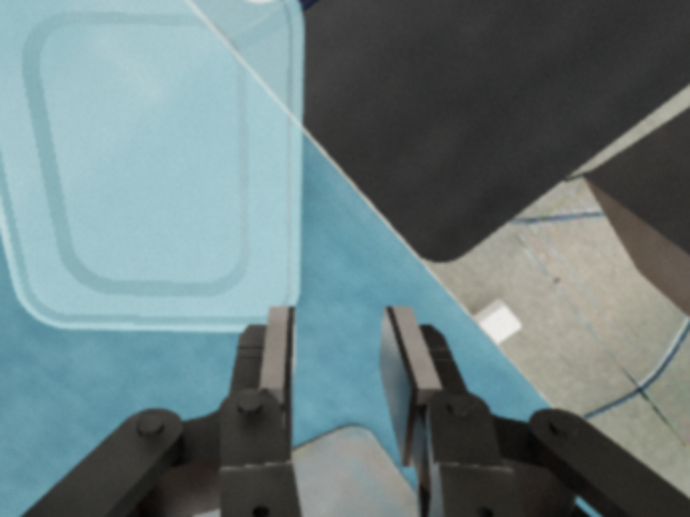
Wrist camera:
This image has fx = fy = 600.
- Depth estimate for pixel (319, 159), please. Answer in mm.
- Close to 233 millimeters.
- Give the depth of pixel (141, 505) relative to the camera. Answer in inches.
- Looks like 4.4 inches.
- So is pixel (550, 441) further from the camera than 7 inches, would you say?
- no
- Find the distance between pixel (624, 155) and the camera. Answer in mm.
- 618 millimeters, roughly.
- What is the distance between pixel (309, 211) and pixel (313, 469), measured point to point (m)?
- Roughly 0.137 meters in a straight line.
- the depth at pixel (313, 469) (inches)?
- It's about 11.8 inches away.
